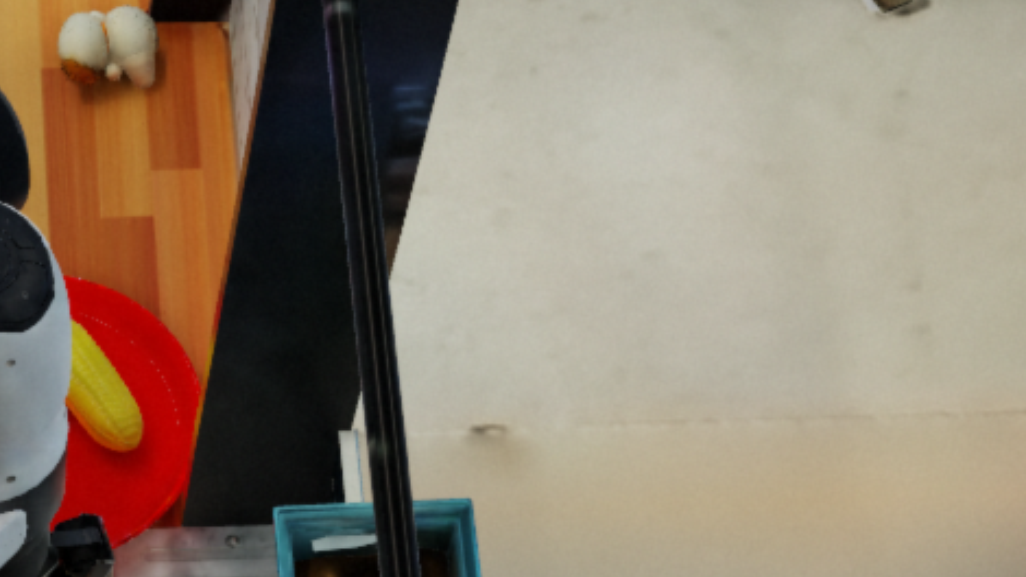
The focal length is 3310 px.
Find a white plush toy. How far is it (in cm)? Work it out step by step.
Pixel: (127, 42)
Endpoints: (57, 44), (159, 47)
Apparent size = sqrt((159 - 57)^2 + (47 - 44)^2) = 102 px
True size ≈ 6.0 cm
Depth = focal length * true size / apparent size = 3310 * 6.0 / 102 = 194.7 cm
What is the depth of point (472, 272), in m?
2.569
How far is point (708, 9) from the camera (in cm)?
272.5
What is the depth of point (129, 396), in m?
1.787
